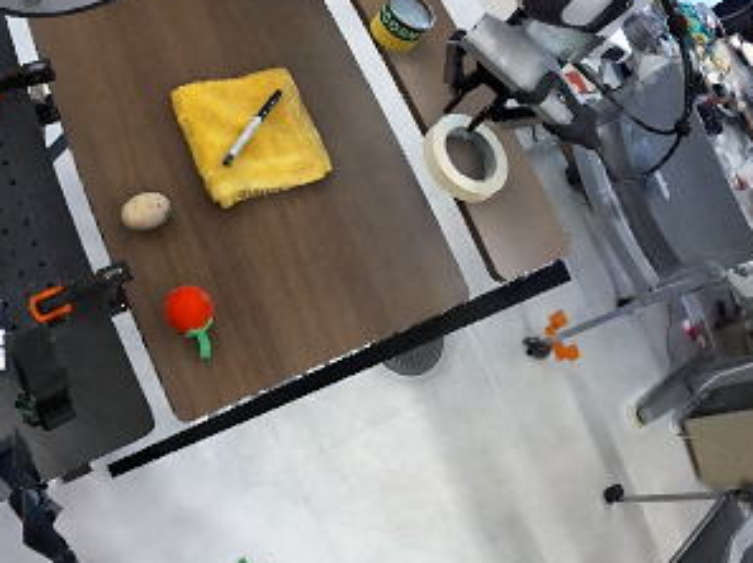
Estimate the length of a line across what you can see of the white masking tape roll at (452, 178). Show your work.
Physical span ≈ 11.1 cm
Opposite edges: (432, 126), (496, 191)
Span in pixels = √((496 − 432)² + (191 − 126)²) = 91 px
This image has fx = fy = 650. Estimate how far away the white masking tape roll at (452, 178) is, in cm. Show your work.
Depth = focal length × physical span / span in pixels = 650 × 11.1 / 91 = 79.3 cm
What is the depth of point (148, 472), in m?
1.361
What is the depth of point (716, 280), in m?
1.285
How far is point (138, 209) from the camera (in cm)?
70.1
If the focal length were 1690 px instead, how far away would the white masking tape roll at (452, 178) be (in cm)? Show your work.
Depth = focal length × physical span / span in pixels = 1690 × 11.1 / 91 = 206.1 cm
